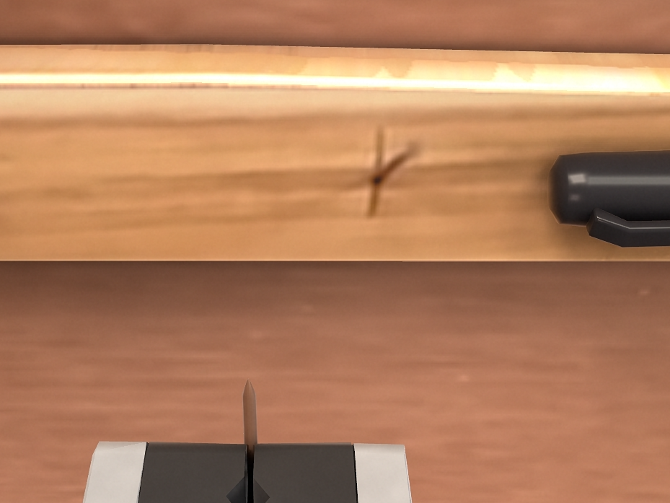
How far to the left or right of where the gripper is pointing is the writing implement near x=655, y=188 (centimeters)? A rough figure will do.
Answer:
right: 5 centimeters
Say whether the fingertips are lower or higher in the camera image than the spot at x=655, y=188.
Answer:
lower
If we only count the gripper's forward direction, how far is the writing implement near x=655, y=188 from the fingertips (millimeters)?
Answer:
34 millimeters
